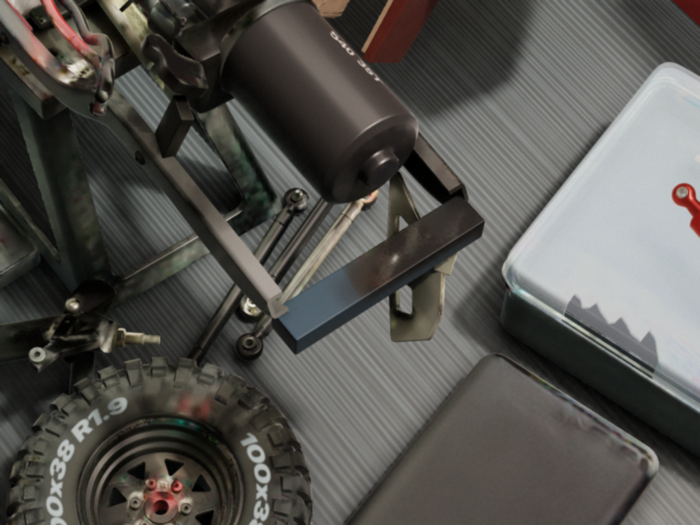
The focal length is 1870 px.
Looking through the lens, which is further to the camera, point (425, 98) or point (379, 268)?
point (425, 98)

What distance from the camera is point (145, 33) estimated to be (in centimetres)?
58.9

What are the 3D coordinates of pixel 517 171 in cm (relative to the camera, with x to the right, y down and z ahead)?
(6.3, -3.4, 70.8)

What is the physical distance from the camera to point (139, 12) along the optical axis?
0.59 meters

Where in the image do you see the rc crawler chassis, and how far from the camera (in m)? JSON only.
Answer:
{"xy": [246, 40], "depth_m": 0.533}

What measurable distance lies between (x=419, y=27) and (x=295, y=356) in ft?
0.42

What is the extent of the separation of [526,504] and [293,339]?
13.6 centimetres

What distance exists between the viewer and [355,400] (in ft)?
2.14

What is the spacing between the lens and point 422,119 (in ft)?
2.35

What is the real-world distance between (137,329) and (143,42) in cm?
16.4

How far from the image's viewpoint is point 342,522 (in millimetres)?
629

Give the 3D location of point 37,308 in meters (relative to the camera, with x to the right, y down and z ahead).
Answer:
(-0.111, 0.016, 0.665)

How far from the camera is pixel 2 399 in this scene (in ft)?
2.12

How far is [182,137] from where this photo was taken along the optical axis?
1.729ft

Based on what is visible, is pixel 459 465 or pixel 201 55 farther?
pixel 459 465

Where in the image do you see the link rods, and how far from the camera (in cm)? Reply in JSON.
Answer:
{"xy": [299, 238], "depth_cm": 67.9}

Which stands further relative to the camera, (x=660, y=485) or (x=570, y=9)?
(x=570, y=9)

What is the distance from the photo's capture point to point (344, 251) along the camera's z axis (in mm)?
685

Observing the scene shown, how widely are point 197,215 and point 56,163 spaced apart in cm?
11.8

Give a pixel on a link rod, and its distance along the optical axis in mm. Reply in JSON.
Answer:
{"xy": [294, 202], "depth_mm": 688}
